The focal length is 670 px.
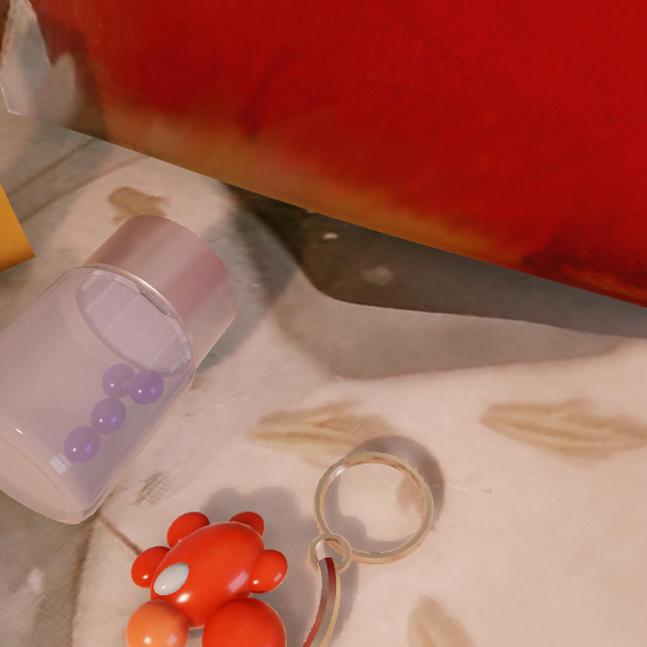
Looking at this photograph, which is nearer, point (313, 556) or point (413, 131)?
point (313, 556)

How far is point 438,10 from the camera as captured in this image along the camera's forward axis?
0.551 ft

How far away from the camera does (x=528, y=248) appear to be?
19.0 cm

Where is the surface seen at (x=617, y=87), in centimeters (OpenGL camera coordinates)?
(6.0, 4.7, -15.7)

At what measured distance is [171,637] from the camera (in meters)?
0.112

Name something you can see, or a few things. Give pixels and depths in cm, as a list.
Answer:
- red figure keychain [201,559]: 12.0 cm
- translucent jar [70,396]: 12.6 cm

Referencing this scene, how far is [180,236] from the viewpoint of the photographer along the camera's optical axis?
0.159 metres

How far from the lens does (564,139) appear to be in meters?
0.169

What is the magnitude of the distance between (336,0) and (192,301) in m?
0.084

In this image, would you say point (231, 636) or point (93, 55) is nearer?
point (231, 636)

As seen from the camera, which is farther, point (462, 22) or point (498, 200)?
point (498, 200)

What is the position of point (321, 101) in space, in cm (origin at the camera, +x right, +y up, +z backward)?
(-0.2, 6.1, -20.0)

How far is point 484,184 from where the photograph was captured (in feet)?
0.611

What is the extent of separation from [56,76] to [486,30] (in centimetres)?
18.2

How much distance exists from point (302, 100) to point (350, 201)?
3.2 cm

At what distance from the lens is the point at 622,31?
15.1 cm

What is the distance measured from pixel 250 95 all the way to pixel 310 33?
0.103 feet

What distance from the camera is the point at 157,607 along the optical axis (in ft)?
0.377
